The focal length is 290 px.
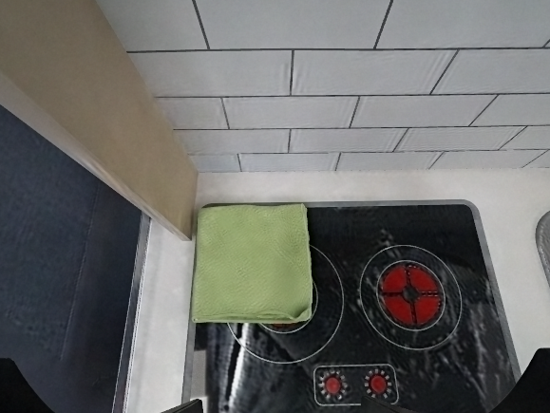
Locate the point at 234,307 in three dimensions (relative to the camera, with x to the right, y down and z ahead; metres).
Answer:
(-0.035, 0.086, 0.251)

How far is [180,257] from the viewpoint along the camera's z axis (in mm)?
283

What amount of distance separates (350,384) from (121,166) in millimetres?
233

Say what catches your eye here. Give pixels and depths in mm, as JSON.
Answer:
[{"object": "green rag", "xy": [250, 241], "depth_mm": 272}]

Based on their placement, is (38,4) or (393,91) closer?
(38,4)

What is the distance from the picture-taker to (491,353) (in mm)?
239

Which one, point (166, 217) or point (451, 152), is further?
point (451, 152)

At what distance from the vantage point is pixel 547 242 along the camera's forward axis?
0.27m

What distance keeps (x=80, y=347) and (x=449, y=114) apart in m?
0.46

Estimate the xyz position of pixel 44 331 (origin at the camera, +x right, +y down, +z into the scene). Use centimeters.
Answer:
(-23.2, 12.7, 30.2)

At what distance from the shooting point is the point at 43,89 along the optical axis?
0.374 ft

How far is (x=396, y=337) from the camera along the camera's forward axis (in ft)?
0.81

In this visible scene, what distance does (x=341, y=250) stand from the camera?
27.6 centimetres

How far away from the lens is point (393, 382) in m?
0.23

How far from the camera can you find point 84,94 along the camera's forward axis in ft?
0.45

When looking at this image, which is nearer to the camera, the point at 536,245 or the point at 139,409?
the point at 139,409

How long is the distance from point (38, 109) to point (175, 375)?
0.727 feet

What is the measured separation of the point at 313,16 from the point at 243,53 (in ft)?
0.15
